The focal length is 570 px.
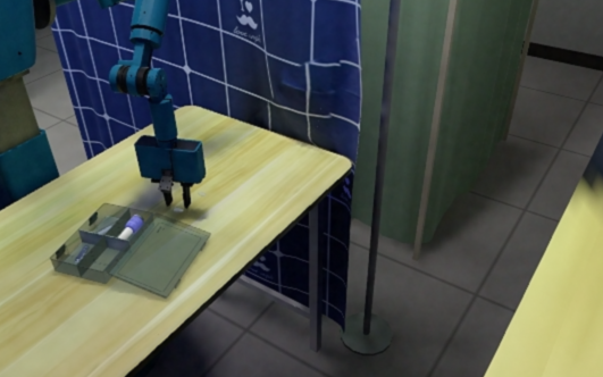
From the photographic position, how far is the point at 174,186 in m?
1.400

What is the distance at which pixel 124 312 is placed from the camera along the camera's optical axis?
107.1 cm

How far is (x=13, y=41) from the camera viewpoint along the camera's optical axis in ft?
4.025

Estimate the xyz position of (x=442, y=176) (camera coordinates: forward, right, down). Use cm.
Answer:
(211.9, 52.3, -4.4)

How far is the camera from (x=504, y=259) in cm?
224.7

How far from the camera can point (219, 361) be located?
73.45 inches

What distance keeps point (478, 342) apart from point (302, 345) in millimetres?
594

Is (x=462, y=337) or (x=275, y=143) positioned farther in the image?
(x=462, y=337)

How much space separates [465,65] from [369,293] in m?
0.824

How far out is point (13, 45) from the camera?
1.230m

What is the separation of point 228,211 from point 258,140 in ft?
1.056

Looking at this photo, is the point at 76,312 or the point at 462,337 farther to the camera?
the point at 462,337

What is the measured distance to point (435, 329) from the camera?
196.7 centimetres

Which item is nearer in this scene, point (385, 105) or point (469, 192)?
point (385, 105)

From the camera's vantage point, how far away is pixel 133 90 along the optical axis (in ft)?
3.662

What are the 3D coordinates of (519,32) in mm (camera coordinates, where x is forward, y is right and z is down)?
(2389, 911, -653)

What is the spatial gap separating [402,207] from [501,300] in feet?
1.601
